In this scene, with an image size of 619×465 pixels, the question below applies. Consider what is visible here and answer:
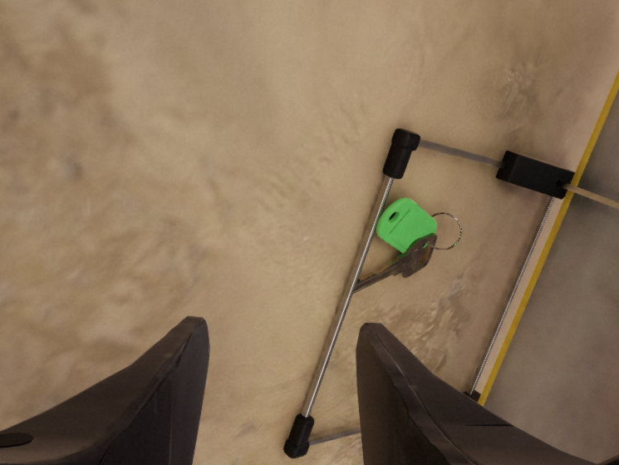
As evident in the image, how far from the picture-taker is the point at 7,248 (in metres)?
0.180

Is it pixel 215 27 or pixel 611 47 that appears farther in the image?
pixel 611 47

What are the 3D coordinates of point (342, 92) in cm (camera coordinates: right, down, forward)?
(1.2, -5.2, 24.3)

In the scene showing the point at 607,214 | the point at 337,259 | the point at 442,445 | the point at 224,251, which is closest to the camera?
the point at 442,445

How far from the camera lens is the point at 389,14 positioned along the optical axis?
0.243 metres

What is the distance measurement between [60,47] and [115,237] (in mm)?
60

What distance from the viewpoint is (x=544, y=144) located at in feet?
1.192

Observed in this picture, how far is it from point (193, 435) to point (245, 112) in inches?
4.51

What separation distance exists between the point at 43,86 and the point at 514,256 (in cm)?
30.0

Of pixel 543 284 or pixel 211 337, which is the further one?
pixel 543 284

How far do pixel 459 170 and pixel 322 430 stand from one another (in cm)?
14.5

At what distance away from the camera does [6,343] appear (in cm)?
19.1

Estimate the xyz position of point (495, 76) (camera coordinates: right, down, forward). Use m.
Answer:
(0.088, -0.073, 0.306)

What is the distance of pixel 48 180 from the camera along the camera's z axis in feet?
0.592

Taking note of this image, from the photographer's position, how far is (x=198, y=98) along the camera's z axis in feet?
0.665

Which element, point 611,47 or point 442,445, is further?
point 611,47

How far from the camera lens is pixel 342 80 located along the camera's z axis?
241 mm

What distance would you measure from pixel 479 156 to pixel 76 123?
199mm

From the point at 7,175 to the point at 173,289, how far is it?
71mm

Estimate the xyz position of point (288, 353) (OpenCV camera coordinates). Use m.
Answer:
(-0.009, 0.053, 0.283)

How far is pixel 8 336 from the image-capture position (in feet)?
0.626

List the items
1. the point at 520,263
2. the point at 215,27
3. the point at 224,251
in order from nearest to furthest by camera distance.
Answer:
the point at 215,27
the point at 224,251
the point at 520,263

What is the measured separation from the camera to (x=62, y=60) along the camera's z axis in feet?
0.559
